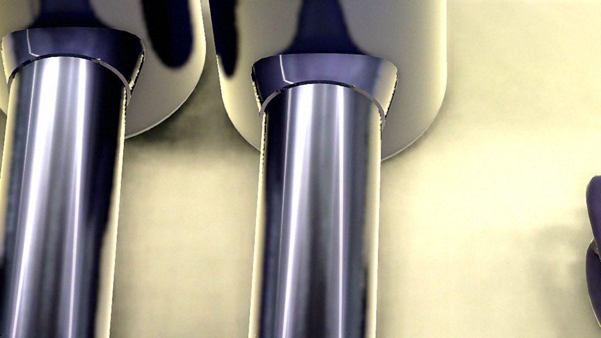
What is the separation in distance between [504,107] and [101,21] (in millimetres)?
131

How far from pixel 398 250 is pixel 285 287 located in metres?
0.073

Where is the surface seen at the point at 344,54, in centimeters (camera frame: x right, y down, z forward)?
(1.2, -3.2, 64.2)

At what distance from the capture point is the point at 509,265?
2.168 feet

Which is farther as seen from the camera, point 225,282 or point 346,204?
point 225,282

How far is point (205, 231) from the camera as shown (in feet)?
2.217

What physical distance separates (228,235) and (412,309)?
61 mm

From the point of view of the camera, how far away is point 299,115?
2.078 ft

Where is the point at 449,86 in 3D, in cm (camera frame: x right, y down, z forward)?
(4.6, -2.6, 71.2)

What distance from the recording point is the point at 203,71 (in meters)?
0.722

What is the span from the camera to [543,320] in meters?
0.646

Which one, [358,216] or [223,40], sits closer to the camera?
[358,216]

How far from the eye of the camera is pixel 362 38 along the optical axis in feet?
2.094

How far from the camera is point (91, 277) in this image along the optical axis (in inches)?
24.20

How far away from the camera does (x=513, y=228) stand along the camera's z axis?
26.39 inches

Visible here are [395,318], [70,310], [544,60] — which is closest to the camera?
[70,310]

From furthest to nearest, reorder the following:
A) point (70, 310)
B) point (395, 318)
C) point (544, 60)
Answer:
1. point (544, 60)
2. point (395, 318)
3. point (70, 310)

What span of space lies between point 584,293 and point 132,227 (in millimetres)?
134

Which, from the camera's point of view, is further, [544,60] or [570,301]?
[544,60]

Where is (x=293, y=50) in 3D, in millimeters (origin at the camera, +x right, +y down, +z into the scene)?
(-2, -33, 642)

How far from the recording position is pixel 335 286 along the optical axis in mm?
601

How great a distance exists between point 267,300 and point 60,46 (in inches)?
4.06

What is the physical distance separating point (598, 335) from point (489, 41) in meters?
0.122
